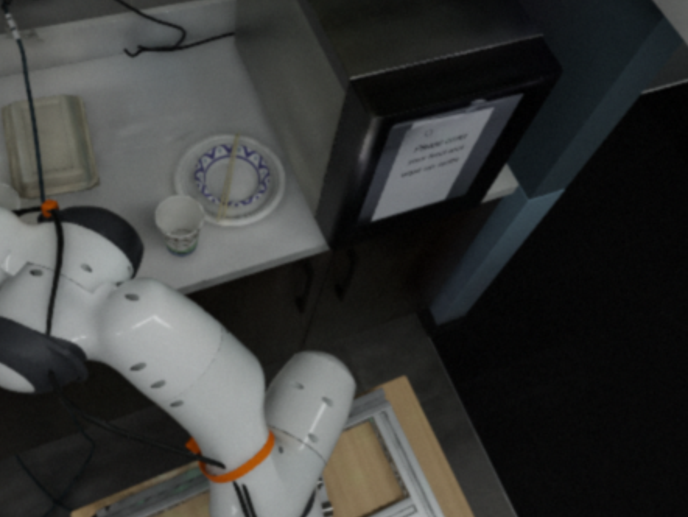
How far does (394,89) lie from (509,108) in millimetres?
228

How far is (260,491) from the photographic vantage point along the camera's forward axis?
83.6 cm

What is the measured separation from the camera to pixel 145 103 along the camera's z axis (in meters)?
1.579

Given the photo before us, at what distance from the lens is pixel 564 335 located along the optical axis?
246.5 centimetres

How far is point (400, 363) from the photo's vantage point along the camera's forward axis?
232.6 cm

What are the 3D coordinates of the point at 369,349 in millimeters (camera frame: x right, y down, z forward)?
(82, 287, 2330)

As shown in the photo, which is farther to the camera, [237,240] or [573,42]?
[237,240]

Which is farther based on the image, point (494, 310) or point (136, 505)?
point (494, 310)

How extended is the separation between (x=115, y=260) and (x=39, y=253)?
78mm

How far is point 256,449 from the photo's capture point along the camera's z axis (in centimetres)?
82.7

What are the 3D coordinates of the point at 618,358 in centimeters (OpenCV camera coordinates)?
(92.2, 33.5, 245.9)

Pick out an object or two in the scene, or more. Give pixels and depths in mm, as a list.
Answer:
- black microwave [435, 59]: 1167 mm

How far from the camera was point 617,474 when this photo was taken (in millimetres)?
2279

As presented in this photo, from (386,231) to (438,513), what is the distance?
54.8 centimetres

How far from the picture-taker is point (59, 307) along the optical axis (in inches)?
29.44

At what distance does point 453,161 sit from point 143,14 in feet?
2.405

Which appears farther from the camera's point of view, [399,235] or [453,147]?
[399,235]

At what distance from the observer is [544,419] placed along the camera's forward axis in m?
2.319
